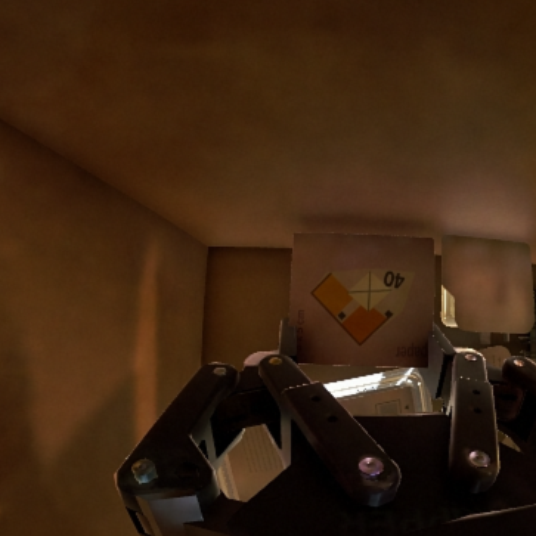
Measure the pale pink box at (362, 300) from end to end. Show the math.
Physical span ≈ 6.1 cm
Endpoints: (289, 298), (434, 302)
Span in the image = √((434 - 289)² + (302 - 298)²) = 145 px
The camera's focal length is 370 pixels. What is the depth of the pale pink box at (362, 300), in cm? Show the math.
Distance = focal length × physical span / span in the image = 370 × 6.1 / 145 = 15.6 cm
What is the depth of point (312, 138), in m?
0.088
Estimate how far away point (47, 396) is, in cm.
9.4
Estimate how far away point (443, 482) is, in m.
0.073
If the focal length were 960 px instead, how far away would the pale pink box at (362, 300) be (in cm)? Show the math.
Distance = focal length × physical span / span in the image = 960 × 6.1 / 145 = 40.4 cm
